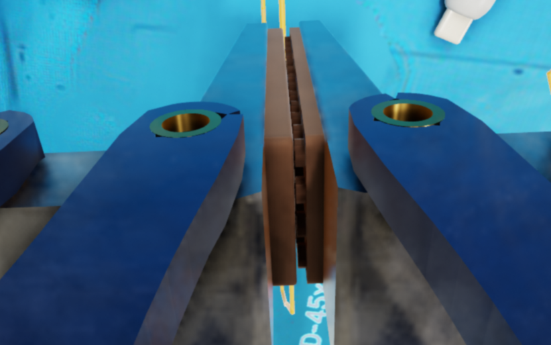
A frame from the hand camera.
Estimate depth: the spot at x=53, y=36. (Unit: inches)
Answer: 5.7 in
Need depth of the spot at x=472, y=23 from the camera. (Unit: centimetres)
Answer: 14.2 cm
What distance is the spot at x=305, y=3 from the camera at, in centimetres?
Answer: 14.0 cm
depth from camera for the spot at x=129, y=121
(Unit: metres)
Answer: 0.157 m
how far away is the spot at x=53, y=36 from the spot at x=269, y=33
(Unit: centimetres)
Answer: 8.5 cm
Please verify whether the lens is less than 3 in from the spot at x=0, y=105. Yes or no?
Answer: No
